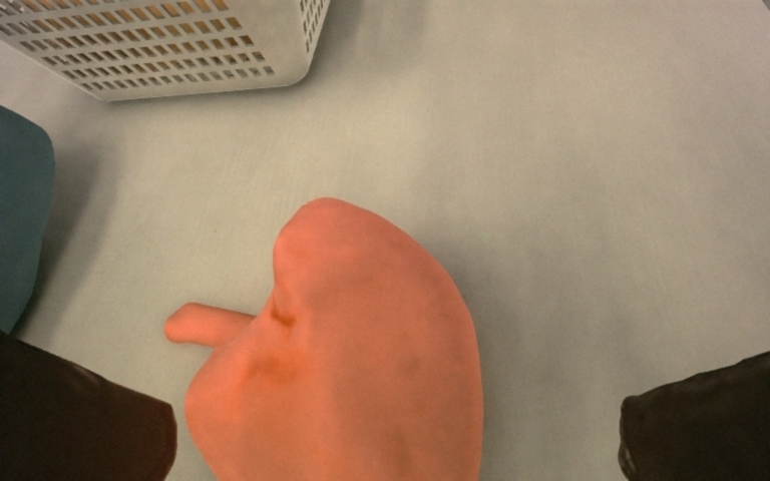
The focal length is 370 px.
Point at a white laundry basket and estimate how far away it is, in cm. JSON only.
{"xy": [286, 28], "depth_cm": 22.8}
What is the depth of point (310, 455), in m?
0.111
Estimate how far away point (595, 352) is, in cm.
15.5
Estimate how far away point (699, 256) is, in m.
0.166
